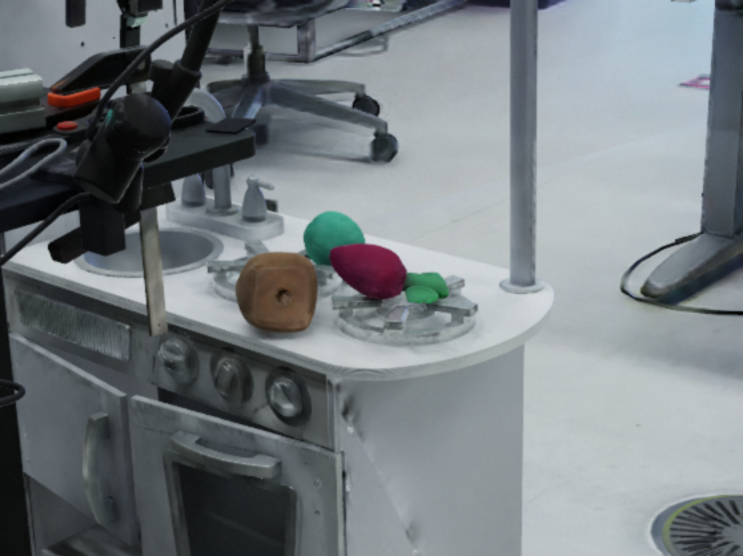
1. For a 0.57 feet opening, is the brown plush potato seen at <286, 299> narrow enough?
yes
